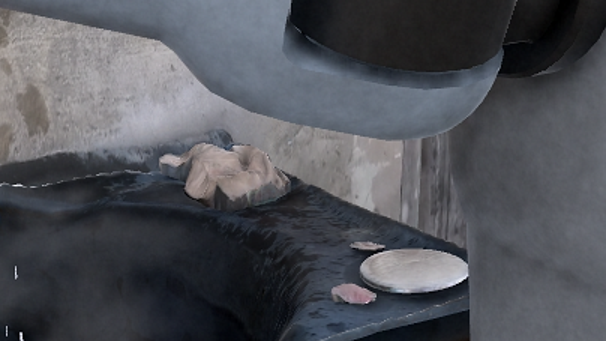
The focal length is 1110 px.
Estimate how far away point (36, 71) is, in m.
1.22
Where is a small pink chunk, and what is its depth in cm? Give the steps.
Pixel: (354, 296)
Opposite edges: (331, 294), (374, 294)
Size in pixels = 374 − 331 = 43 px
Physical size ≈ 3.7 cm
Distance = focal length × physical size ÷ size in pixels = 1110 × 3.7 ÷ 43 = 95.5 cm
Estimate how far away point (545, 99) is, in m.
0.54
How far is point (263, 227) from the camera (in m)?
1.13
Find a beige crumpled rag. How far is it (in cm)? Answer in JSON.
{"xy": [245, 175], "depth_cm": 117.6}
